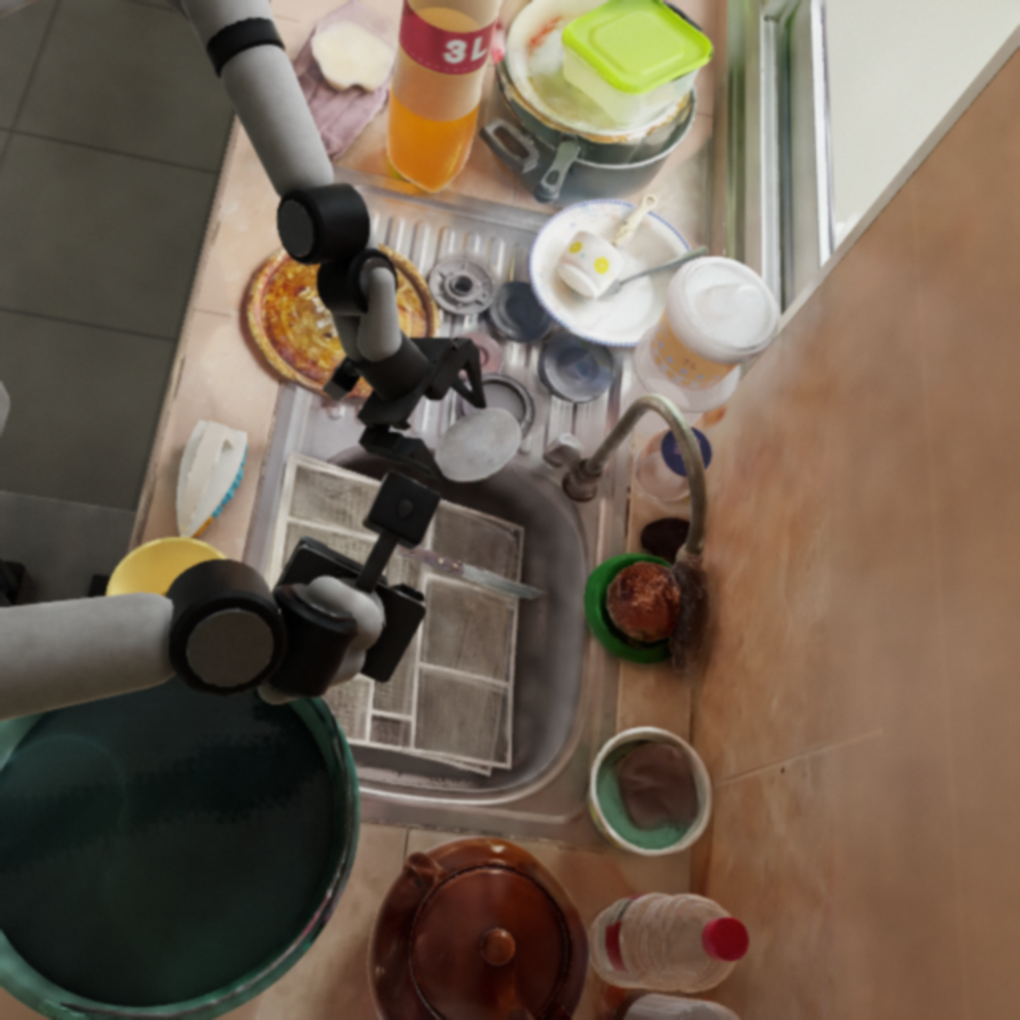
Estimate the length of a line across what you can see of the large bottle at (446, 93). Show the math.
Actual size ≈ 10.7 cm
Opposite edges: (390, 85), (479, 98)
Apparent size = √((479 - 390)² + (98 - 85)²) = 90 px
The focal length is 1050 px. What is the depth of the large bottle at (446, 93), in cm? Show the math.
Depth = focal length × actual size / apparent size = 1050 × 10.7 / 90 = 124.8 cm
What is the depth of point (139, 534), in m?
1.144
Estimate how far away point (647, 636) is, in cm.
117.9
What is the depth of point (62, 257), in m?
2.244
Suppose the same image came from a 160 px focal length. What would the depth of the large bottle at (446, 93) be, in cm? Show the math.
Depth = focal length × actual size / apparent size = 160 × 10.7 / 90 = 19.0 cm
